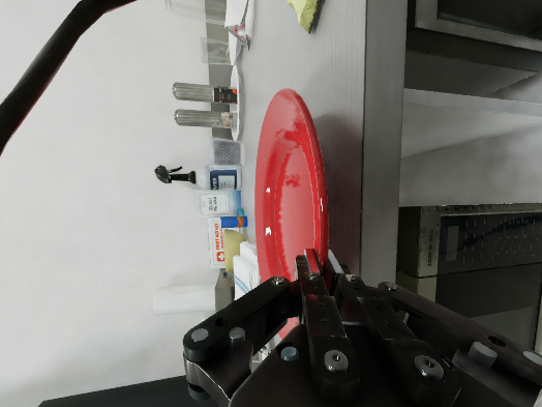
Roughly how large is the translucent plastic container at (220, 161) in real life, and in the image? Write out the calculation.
Actual size ~ 11.5 cm
Edges: (209, 153), (244, 153)
Size in pixels = 244 - 209 = 35 px
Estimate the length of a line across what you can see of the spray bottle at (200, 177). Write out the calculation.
Actual size ~ 30.5 cm
Edges: (156, 177), (242, 177)
Size in pixels = 242 - 156 = 86 px
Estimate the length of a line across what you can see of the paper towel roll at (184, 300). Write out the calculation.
Actual size ~ 9.9 cm
Edges: (183, 286), (185, 312)
Size in pixels = sqrt((185 - 183)**2 + (312 - 286)**2) = 26 px
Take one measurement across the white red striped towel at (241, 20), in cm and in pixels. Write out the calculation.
Actual size ~ 7.0 cm
Edges: (225, 20), (254, 20)
Size in pixels = 254 - 225 = 29 px
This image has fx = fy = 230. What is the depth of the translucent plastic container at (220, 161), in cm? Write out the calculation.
Distance = focal length * actual size / size in pixels = 230 * 11.5 / 35 = 75.6 cm
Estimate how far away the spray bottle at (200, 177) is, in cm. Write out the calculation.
Distance = focal length * actual size / size in pixels = 230 * 30.5 / 86 = 81.6 cm
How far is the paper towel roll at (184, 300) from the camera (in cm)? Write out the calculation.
Distance = focal length * actual size / size in pixels = 230 * 9.9 / 26 = 87.6 cm
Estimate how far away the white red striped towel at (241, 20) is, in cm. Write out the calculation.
Distance = focal length * actual size / size in pixels = 230 * 7.0 / 29 = 55.5 cm
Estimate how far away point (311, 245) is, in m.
0.206
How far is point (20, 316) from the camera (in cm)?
83.7
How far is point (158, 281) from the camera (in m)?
0.938
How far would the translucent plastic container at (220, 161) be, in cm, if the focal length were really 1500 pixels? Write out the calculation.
Distance = focal length * actual size / size in pixels = 1500 * 11.5 / 35 = 492.9 cm
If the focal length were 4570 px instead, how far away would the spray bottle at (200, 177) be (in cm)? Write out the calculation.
Distance = focal length * actual size / size in pixels = 4570 * 30.5 / 86 = 1620.8 cm
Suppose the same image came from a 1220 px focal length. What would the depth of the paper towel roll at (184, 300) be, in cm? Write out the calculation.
Distance = focal length * actual size / size in pixels = 1220 * 9.9 / 26 = 464.5 cm
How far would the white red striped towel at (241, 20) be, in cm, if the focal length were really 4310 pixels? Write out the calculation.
Distance = focal length * actual size / size in pixels = 4310 * 7.0 / 29 = 1040.3 cm
